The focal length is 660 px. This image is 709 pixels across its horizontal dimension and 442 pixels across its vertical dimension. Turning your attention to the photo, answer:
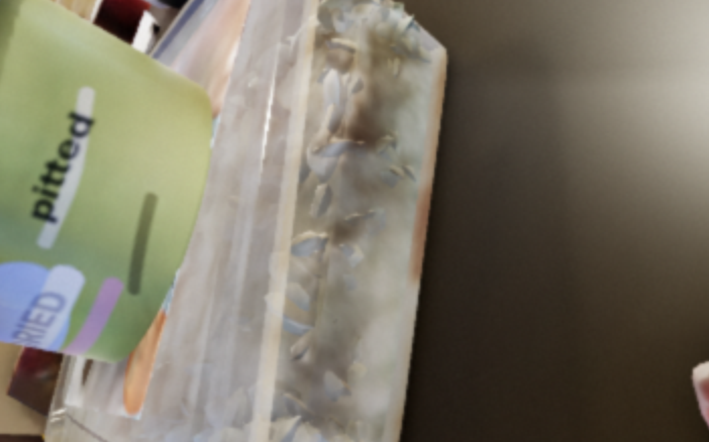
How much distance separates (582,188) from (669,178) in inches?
0.72

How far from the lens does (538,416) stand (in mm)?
133

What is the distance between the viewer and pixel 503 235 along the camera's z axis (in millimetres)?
159

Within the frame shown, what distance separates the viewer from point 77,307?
137 millimetres

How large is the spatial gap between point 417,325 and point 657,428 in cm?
6.7

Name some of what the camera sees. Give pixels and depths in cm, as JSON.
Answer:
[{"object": "tub", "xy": [31, 101], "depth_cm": 12.8}, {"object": "clear plastic food container", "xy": [374, 69], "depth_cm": 18.1}]

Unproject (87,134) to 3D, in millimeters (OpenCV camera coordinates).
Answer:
(-56, -18, 134)

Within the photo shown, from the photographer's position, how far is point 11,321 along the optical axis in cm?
13.6

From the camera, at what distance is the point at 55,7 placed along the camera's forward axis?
0.15 meters

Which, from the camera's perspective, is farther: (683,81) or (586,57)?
(586,57)

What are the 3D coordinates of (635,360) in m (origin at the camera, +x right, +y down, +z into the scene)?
(0.047, 0.024, 0.122)

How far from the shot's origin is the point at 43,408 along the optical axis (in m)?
0.34

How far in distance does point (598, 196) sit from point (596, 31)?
42mm

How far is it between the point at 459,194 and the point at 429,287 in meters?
0.03

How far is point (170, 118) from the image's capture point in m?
0.15

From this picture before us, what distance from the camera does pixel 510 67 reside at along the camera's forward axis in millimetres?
181
